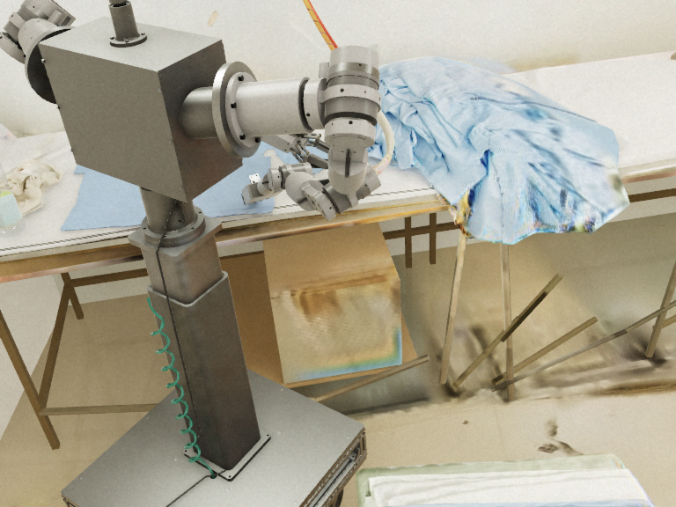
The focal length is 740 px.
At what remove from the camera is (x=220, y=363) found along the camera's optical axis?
1.76 metres

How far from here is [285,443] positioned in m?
2.02

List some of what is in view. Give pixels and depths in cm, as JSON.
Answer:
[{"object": "hose", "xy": [391, 140], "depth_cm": 216.0}]

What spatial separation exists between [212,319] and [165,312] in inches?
4.16

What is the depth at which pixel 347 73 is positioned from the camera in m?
1.19

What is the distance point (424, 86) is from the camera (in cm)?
239.4

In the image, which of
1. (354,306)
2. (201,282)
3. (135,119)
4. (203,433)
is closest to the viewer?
(135,119)

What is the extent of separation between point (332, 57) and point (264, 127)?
0.532 feet

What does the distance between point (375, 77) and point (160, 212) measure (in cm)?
56.2

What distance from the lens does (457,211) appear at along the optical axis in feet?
7.11

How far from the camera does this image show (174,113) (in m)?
1.28

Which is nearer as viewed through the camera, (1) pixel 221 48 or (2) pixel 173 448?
(1) pixel 221 48

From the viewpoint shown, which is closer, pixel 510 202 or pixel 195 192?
pixel 195 192

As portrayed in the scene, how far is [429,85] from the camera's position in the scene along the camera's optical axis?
7.845ft

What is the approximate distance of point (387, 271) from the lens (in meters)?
2.35

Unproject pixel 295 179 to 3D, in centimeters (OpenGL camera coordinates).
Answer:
(-9.8, 17.1, -168.9)

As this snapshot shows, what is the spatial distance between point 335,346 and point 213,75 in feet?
4.24

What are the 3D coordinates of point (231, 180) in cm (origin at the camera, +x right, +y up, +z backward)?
(-32.8, 22.5, -228.0)
